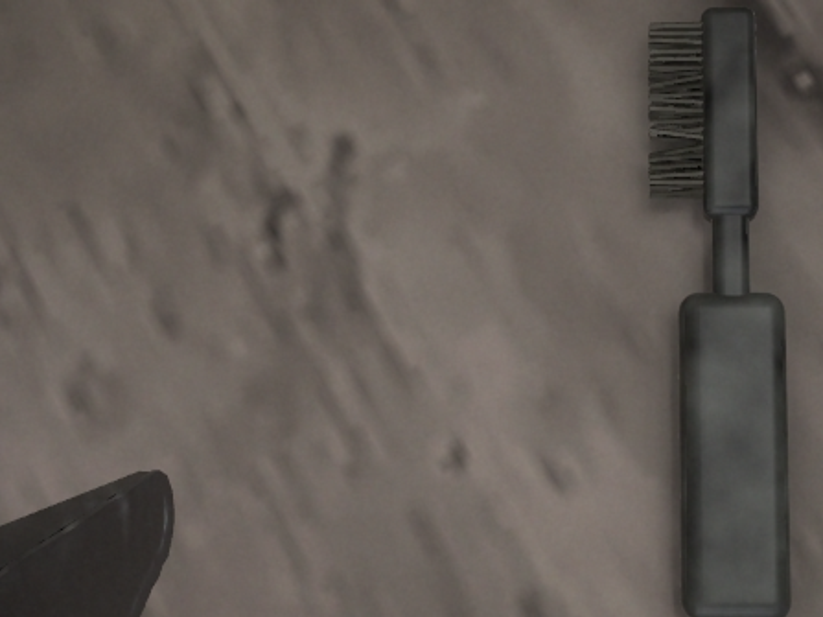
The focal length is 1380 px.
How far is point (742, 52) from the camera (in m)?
0.226
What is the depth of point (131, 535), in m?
0.115
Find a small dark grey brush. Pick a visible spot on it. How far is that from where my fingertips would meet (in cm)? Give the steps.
Where the fingertips would meet: pixel (727, 459), depth ≈ 13.2 cm
Small dark grey brush: pixel (722, 407), depth ≈ 21.6 cm
Forward = object depth − fingertip depth = 21.6 − 13.2 = 8.4 cm
Right of the fingertips ≈ 1.3 cm
Down from the fingertips ≈ 0.0 cm
Distance = √(forward² + right² + down²) = √(8.4² + 1.3² + 0.0²) = 8.5 cm
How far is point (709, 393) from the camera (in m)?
0.216
